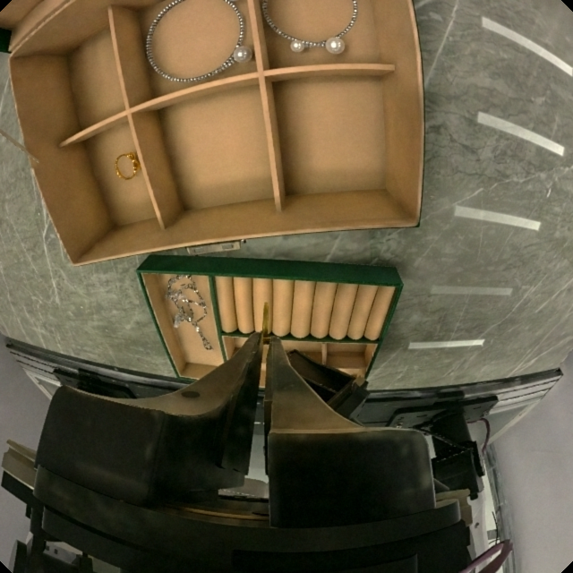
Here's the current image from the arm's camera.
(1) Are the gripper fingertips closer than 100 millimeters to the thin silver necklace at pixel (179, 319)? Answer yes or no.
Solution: No.
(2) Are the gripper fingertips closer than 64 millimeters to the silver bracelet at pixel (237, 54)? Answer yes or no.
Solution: No.
